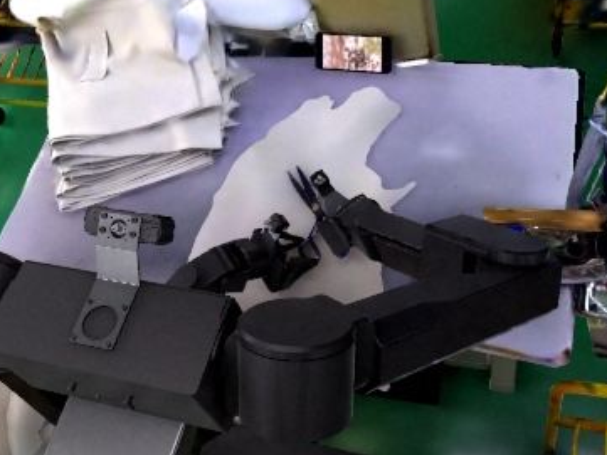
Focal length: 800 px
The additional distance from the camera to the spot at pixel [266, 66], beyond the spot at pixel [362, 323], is 0.9 m.
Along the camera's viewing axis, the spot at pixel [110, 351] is 0.8 m out.
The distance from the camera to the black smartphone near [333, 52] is 1.7 m.
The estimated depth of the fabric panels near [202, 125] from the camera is 1.6 m.
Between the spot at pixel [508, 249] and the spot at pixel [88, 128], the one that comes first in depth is the spot at pixel [508, 249].
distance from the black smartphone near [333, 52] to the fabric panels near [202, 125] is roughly 0.3 m
